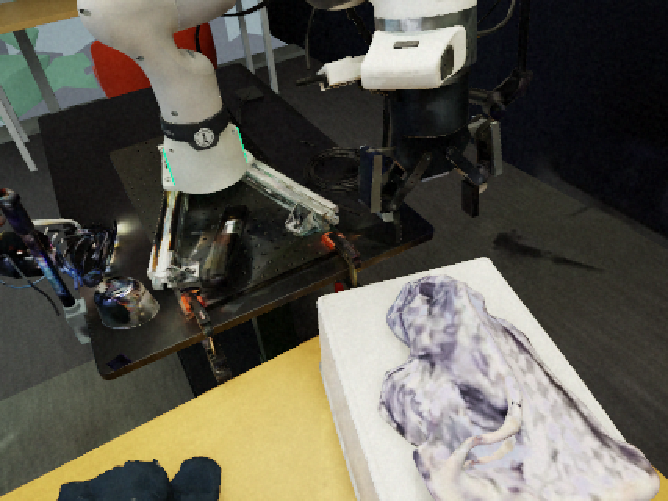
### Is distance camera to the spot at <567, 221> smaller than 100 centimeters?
no

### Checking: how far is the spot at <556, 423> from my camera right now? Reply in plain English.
55.4 centimeters.

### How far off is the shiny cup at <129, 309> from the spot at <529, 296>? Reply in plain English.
roughly 151.4 centimeters

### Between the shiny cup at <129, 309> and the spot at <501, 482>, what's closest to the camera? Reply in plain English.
The spot at <501, 482>, by the look of it.

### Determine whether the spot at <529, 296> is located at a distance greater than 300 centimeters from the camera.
no

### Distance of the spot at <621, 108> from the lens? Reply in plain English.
Depth: 195.9 centimeters.

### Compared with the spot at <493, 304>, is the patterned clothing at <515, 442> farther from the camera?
no

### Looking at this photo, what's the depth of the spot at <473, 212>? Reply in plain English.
It's roughly 56.4 centimeters from the lens.

